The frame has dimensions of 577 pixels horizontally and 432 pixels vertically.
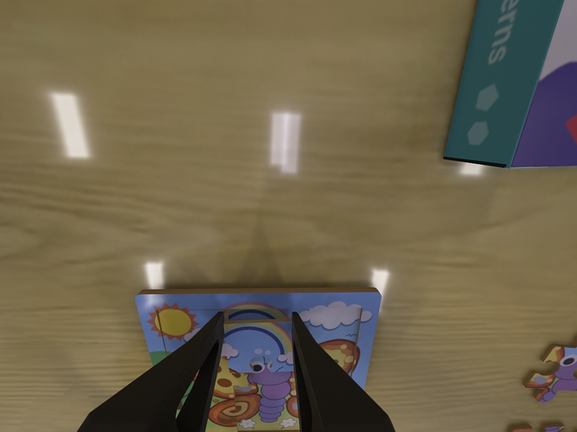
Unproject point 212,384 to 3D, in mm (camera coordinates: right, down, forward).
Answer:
(-40, 86, 112)

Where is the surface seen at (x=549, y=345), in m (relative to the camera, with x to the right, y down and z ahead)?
(0.181, 0.092, 0.172)

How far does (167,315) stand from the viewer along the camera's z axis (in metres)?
0.135

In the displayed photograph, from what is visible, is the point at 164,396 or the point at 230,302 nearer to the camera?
the point at 164,396

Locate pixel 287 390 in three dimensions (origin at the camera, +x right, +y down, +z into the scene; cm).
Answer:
(-0.3, 13.1, 16.9)

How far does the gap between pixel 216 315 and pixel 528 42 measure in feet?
0.566

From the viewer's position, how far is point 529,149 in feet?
0.283

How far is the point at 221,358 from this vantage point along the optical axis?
15.0cm

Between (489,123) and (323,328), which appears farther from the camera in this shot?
(323,328)

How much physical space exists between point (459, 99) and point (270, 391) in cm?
21.6

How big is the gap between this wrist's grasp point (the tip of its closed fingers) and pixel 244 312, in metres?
0.011

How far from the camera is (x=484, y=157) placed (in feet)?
0.319

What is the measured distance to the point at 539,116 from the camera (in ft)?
0.270

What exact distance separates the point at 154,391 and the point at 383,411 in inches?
2.75

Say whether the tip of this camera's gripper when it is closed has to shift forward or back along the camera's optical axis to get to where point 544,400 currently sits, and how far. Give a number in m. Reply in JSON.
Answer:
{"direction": "forward", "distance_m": 0.053}

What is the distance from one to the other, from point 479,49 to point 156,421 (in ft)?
0.577

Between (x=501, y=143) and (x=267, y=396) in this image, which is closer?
(x=501, y=143)

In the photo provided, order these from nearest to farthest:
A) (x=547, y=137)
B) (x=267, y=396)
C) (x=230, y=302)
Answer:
1. (x=547, y=137)
2. (x=230, y=302)
3. (x=267, y=396)

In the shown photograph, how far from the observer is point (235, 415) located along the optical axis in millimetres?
175

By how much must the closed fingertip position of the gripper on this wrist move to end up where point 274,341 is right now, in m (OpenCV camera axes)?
(0.010, 0.014, 0.002)

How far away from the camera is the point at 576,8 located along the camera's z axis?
0.073 metres

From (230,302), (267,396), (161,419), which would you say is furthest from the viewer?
(267,396)

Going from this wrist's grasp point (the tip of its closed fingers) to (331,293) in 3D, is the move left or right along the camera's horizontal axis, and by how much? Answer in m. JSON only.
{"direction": "right", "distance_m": 0.044}

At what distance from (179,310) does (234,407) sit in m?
0.098

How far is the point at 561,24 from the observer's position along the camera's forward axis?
2.90 inches

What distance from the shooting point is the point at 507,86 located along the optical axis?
0.288ft
